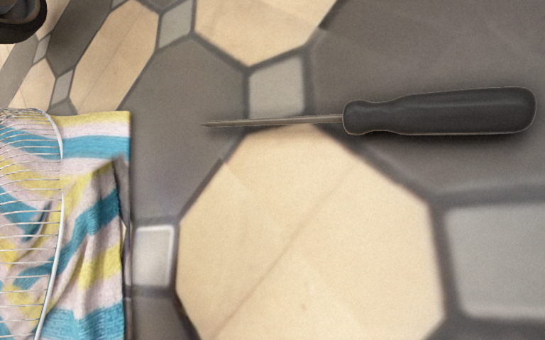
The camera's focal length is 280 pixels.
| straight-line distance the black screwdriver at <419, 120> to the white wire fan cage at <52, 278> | 30cm |
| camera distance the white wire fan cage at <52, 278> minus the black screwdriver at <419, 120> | 12cm |
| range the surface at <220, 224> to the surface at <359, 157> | 10cm |
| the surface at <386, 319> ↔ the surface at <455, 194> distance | 6cm |
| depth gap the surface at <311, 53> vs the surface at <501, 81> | 6cm |
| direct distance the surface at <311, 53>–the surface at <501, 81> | 10cm |
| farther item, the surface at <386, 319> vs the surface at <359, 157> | The surface at <359, 157> |
